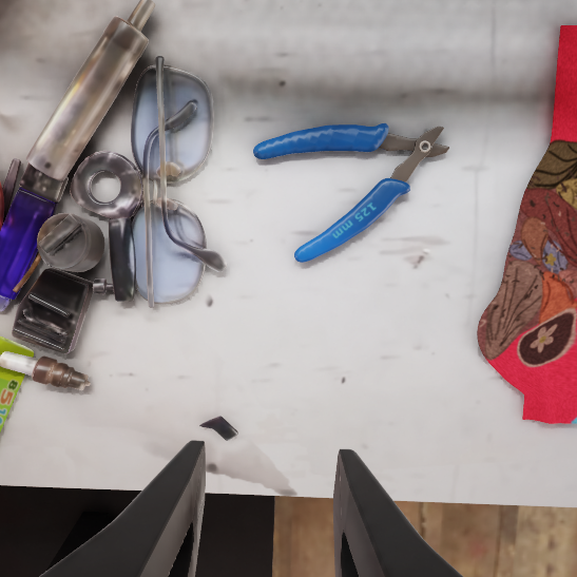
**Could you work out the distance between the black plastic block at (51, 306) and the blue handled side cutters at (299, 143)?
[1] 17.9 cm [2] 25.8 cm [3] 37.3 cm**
1

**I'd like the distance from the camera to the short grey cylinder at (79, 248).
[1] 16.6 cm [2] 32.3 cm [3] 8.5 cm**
2

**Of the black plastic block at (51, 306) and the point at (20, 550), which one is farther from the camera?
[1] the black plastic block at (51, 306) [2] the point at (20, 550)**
2

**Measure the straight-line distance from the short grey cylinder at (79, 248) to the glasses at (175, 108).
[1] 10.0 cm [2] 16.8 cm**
1

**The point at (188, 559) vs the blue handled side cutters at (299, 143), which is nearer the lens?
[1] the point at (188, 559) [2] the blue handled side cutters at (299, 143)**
1

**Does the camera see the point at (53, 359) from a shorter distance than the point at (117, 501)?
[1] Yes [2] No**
1

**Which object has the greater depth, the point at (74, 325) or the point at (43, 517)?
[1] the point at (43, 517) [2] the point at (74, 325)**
1

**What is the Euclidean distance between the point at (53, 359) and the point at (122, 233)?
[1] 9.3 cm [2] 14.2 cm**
1

